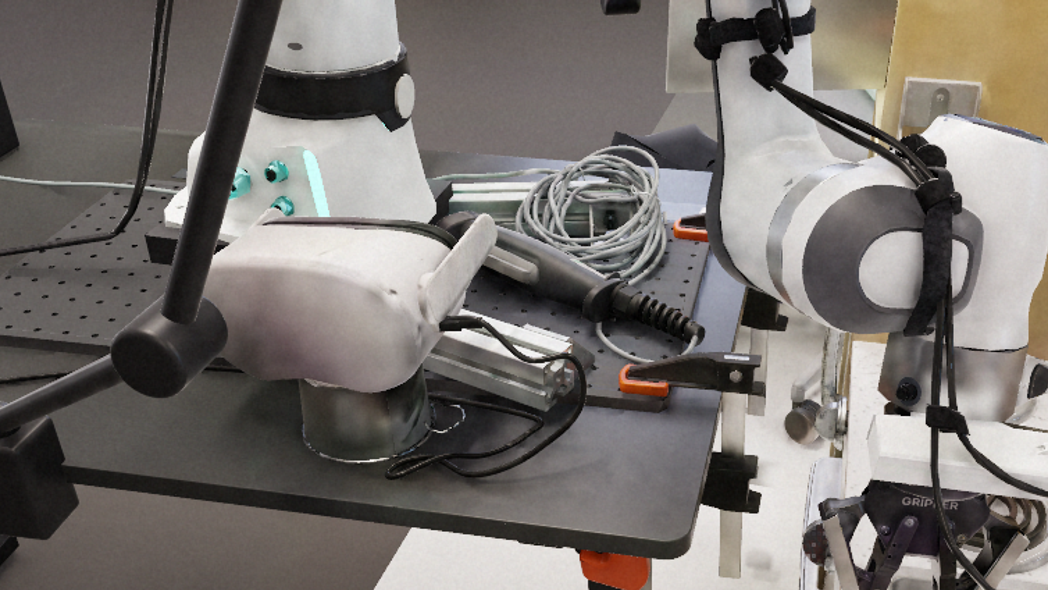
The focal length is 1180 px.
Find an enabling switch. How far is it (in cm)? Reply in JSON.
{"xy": [528, 266], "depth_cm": 97.5}
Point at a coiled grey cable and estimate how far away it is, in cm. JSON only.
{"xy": [645, 182], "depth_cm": 105.7}
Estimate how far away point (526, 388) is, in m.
0.854
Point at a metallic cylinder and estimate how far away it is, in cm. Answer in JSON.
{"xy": [335, 415], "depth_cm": 80.7}
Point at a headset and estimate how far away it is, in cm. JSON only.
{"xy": [288, 304], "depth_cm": 76.2}
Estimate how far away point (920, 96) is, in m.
1.084
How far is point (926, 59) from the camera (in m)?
1.075
